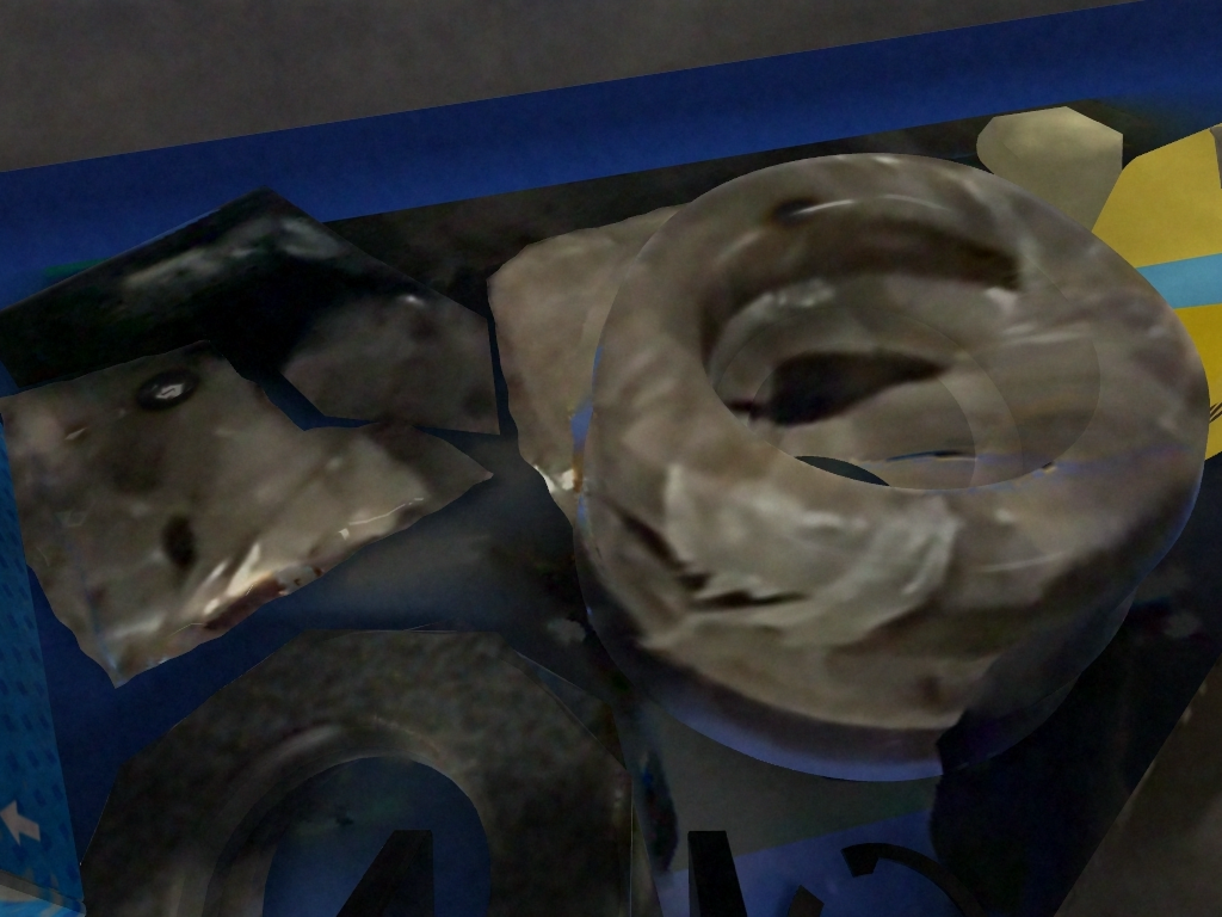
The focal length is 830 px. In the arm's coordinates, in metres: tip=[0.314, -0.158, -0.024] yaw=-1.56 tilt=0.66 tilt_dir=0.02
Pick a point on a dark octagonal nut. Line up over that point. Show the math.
Dark octagonal nut: pixel (352, 711)
Spot straight below the gripper: (570, 897)
Error right in the picture ≈ -0.051 m
Error up in the picture ≈ 0.038 m
Picture right, in the arm's axes = (cos(yaw), sin(yaw)) = (cos(-1.56), sin(-1.56)) = (0.011, -1.000)
Picture up, in the arm's axes = (-sin(yaw), cos(yaw)) = (1.000, 0.011)
Move = error right × picture right + error up × picture up = -0.051 × (0.011, -1.000) + 0.038 × (1.000, 0.011) = (0.037, 0.051) m
New position = tip + move = (0.314, -0.158) + (0.037, 0.051) = (0.351, -0.107) m
Distance to move = √(0.037² + 0.051²) = 0.063 m
Lined up to begin with (within 0.02 m)? 0.063 ≥ 0.02, so no
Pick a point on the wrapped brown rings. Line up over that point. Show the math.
Wrapped brown rings: pixel (938, 272)
Spot straight below the gripper: (570, 897)
Error right in the picture ≈ 0.089 m
Error up in the picture ≈ 0.131 m
Picture right, in the arm's axes = (cos(yaw), sin(yaw)) = (cos(-1.56), sin(-1.56)) = (0.011, -1.000)
Picture up, in the arm's axes = (-sin(yaw), cos(yaw)) = (1.000, 0.011)
Move = error right × picture right + error up × picture up = 0.089 × (0.011, -1.000) + 0.131 × (1.000, 0.011) = (0.132, -0.088) m
New position = tip + move = (0.314, -0.158) + (0.132, -0.088) = (0.446, -0.246) m
Distance to move = √(0.132² + (-0.088)²) = 0.159 m
Lined up to begin with (within 0.02 m)? 0.159 ≥ 0.02, so no
